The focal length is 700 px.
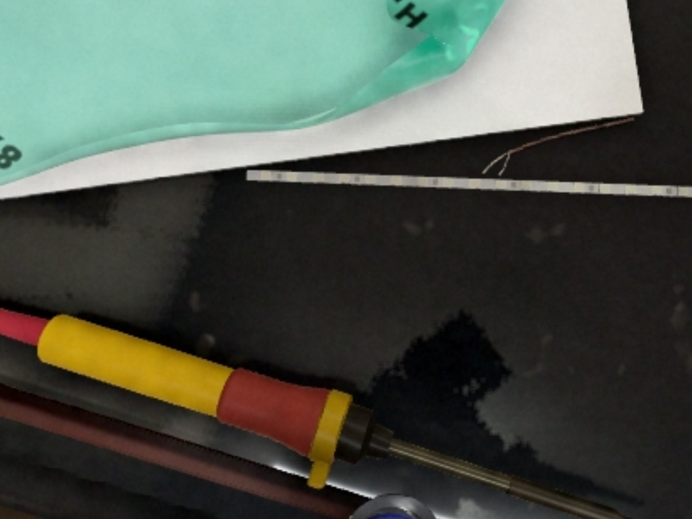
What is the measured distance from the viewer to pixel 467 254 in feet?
0.73

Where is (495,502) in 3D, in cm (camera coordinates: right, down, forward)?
(4.7, 7.7, 22.1)

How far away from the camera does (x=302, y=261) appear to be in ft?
0.74

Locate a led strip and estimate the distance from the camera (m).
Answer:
(691,189), 0.215 m

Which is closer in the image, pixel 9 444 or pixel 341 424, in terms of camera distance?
pixel 341 424

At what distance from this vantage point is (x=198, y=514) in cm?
28.5

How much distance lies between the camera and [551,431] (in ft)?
0.72

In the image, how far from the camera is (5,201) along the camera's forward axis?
23.4 cm

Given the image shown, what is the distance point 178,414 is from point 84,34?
0.12m

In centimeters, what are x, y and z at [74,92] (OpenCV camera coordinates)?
(-8.6, -5.3, 22.8)

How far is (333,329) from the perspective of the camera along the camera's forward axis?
225 mm

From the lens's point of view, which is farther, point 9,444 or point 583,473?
point 9,444

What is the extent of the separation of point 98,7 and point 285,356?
0.13 m

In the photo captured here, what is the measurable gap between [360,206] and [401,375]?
0.182 feet

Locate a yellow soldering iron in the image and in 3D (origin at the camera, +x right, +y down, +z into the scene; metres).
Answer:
(239, 400), at (-0.031, 0.041, 0.209)

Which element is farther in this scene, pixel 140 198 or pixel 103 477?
pixel 103 477

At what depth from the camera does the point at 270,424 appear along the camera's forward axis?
0.21 meters

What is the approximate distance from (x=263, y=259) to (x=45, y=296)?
71 millimetres

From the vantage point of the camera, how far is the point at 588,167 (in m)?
0.22
